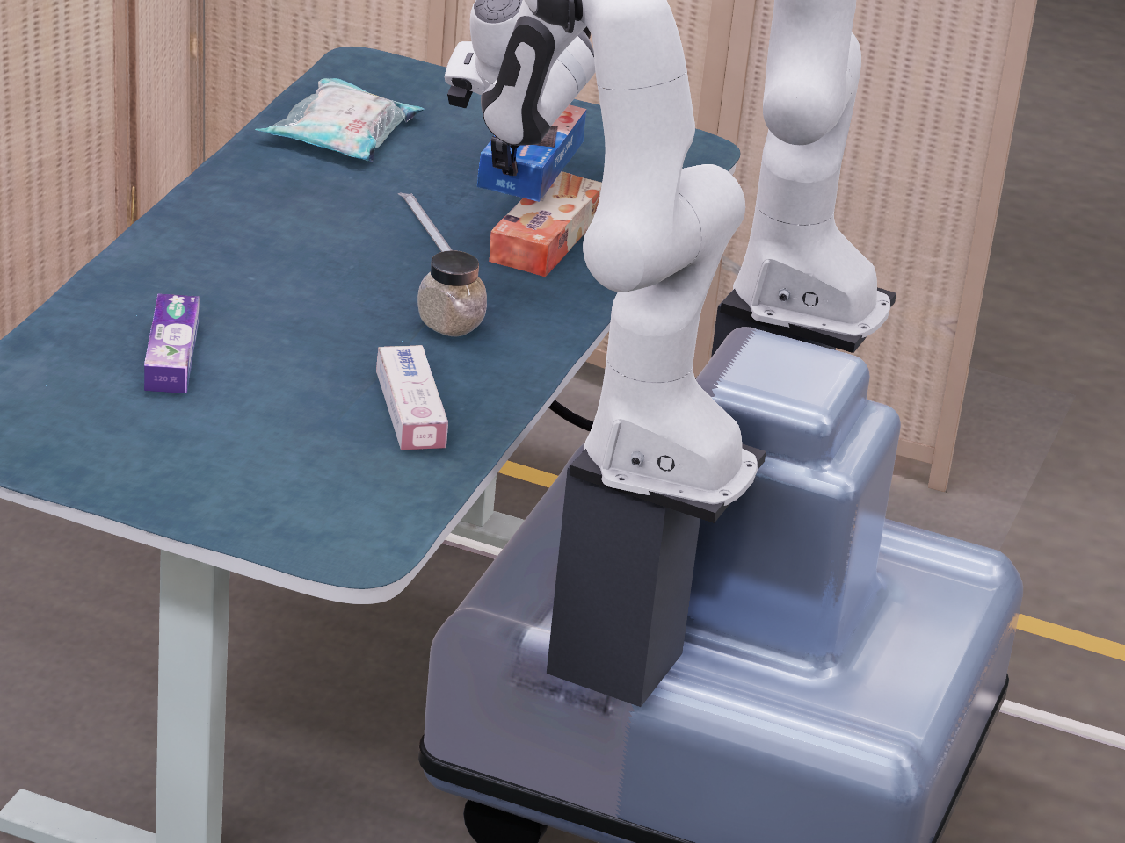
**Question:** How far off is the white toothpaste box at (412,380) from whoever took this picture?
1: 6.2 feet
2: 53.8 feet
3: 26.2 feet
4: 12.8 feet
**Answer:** 4

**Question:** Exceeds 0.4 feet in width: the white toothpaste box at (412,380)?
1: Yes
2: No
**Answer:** 2

